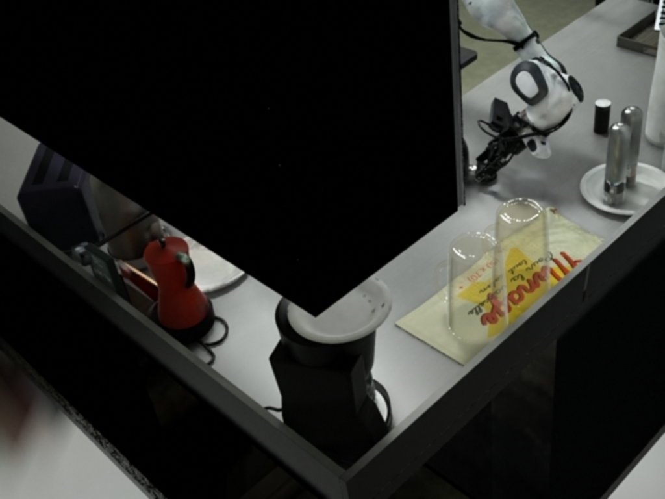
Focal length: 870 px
3D dist the small black container at pixel (x=601, y=123) to the red moka pot at pixel (x=178, y=284) = 4.1 ft
closer to viewer the spot at (x=645, y=146) vs the spot at (x=232, y=186) = the spot at (x=232, y=186)
Distance (the spot at (x=232, y=186), the spot at (x=334, y=410)) = 1.7 ft
distance from camera to the small black container at pixel (x=601, y=123) = 7.8 ft
